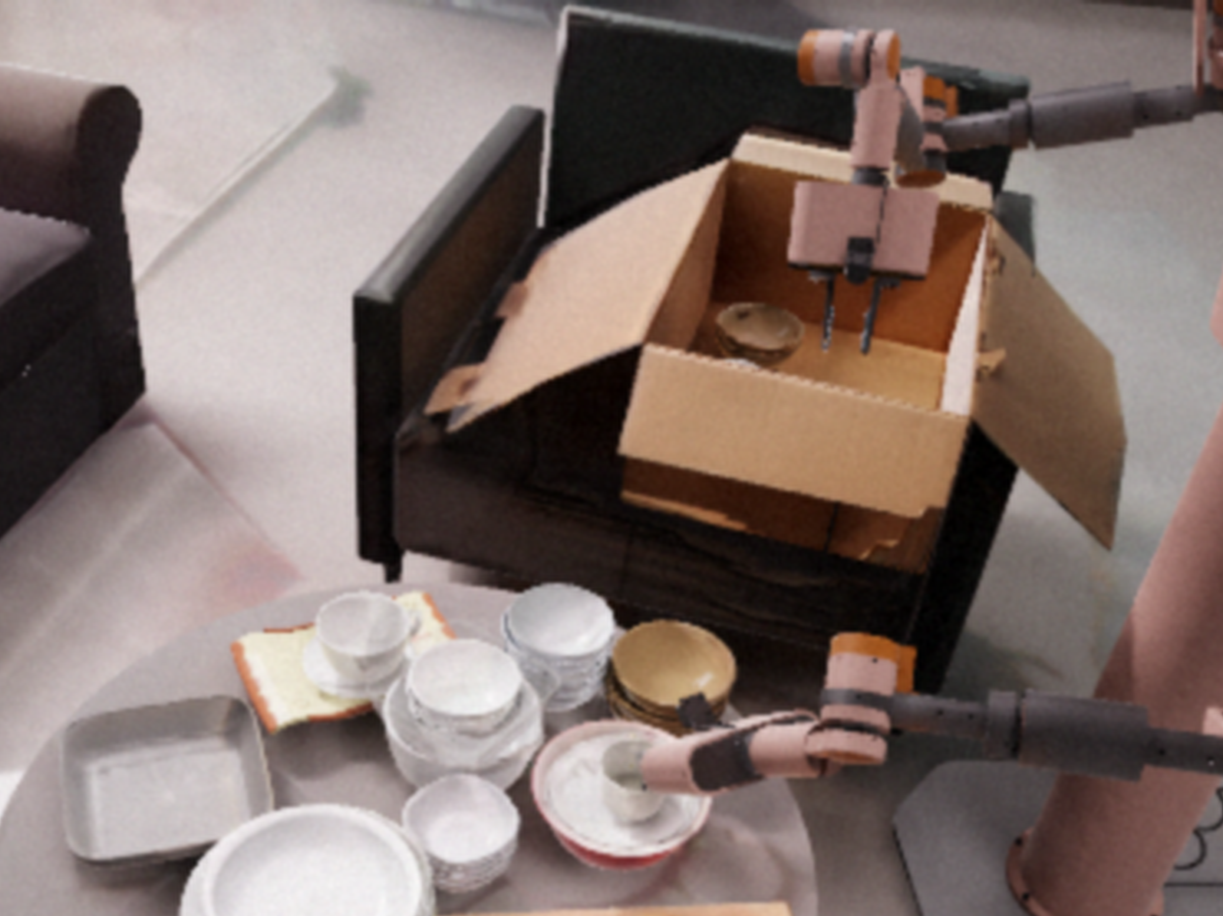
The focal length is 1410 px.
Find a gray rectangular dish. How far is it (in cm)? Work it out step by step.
Position in the image: (199, 746)
Edges: (62, 798), (266, 764)
Span in pixels = sqrt((266 - 62)^2 + (798 - 764)^2) = 207 px
True span: about 20.0 cm
Depth = focal length * true span / span in pixels = 1410 * 20.0 / 207 = 136.2 cm
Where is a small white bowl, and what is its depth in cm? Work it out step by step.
Position in the image: (473, 690)
Edges: (408, 680), (520, 680)
Span in pixels = 520 - 408 = 112 px
True span: about 11.2 cm
Depth = focal length * true span / span in pixels = 1410 * 11.2 / 112 = 141.0 cm
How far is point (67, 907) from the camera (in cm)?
132.2
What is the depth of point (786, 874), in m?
1.411
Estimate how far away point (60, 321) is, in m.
2.333
